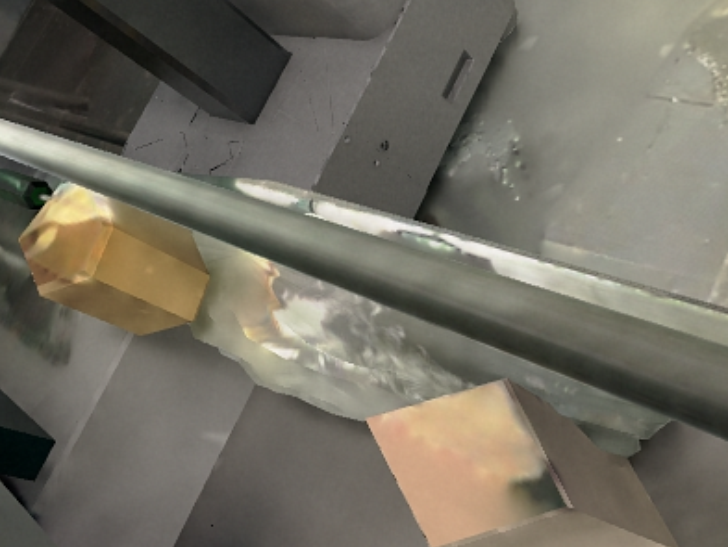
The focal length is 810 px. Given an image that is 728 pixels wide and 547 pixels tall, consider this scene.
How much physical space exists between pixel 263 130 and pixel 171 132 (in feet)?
0.73

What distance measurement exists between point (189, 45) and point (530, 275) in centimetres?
75.2

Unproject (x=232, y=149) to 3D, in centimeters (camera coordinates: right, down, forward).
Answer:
(-18.8, -17.9, 118.5)

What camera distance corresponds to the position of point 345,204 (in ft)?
1.98

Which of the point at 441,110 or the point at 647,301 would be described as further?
the point at 441,110

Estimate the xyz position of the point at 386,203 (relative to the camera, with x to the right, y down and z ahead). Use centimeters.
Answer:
(3.2, -9.8, 112.7)

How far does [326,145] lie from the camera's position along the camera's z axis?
1054 millimetres

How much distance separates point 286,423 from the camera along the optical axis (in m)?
0.59

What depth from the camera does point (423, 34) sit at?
1.09 meters

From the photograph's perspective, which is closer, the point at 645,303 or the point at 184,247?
the point at 645,303

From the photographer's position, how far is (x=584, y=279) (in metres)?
0.45

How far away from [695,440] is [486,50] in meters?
0.88

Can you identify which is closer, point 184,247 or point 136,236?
point 136,236

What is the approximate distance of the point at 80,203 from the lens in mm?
488

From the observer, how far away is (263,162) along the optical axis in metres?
1.12

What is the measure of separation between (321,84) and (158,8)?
0.23 metres

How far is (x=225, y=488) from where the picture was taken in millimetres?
606
